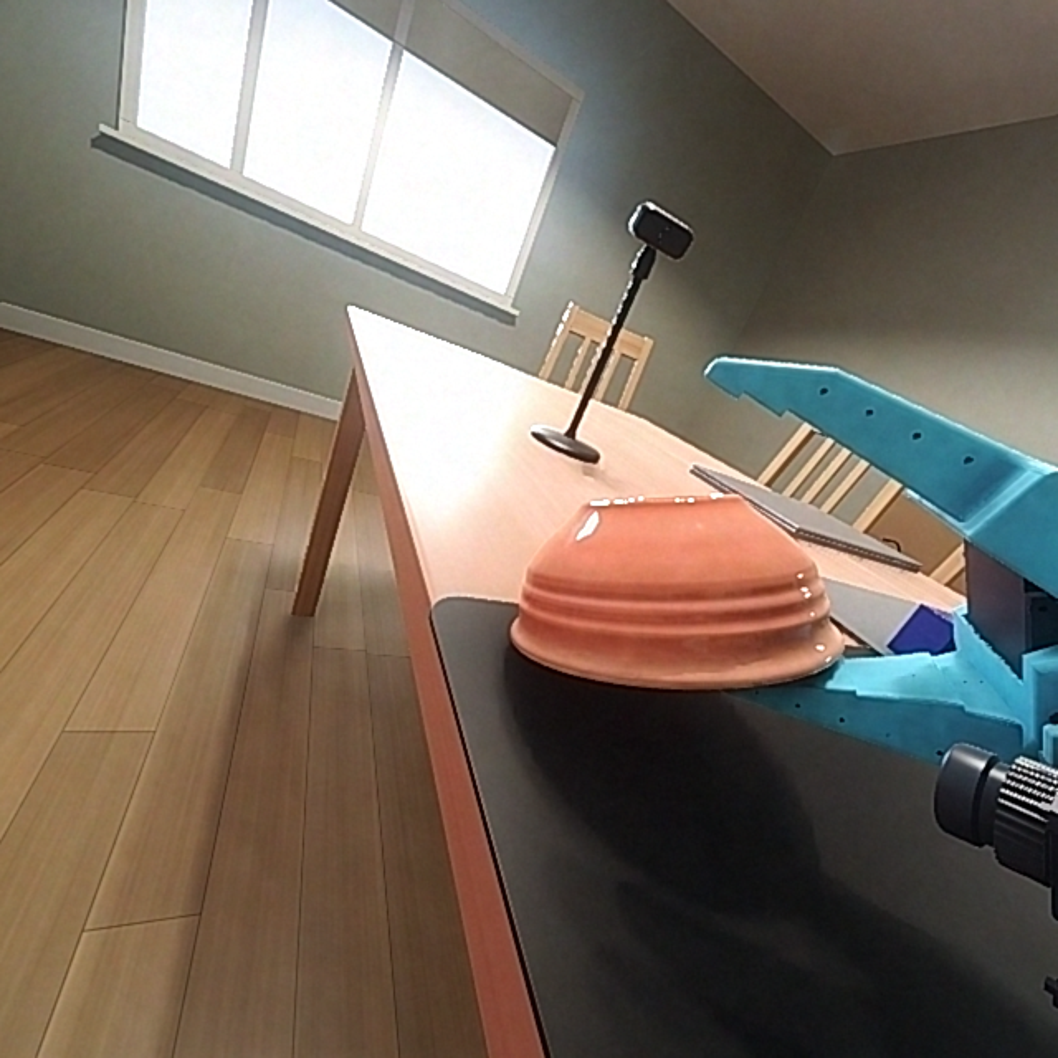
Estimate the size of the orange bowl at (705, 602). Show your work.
Physical span: about 8.4 cm
Edge pixels: (521, 591), (824, 591)
Span in the image = 824 - 521 = 303 px
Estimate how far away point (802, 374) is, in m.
0.106
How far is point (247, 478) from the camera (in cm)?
178.1
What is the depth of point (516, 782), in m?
0.120
